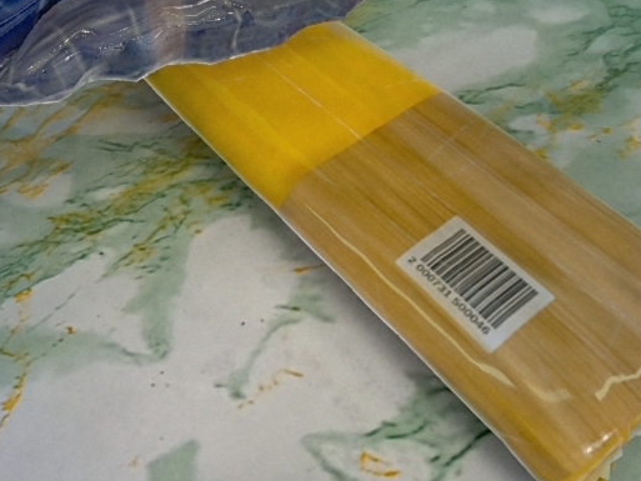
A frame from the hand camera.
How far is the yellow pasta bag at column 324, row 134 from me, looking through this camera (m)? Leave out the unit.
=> 0.254
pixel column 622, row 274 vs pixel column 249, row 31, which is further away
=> pixel column 622, row 274
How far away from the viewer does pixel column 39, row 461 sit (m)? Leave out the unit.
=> 0.230
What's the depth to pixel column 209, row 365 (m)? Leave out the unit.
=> 0.246
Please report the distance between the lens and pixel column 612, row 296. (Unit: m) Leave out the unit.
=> 0.217
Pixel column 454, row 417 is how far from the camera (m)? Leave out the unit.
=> 0.234
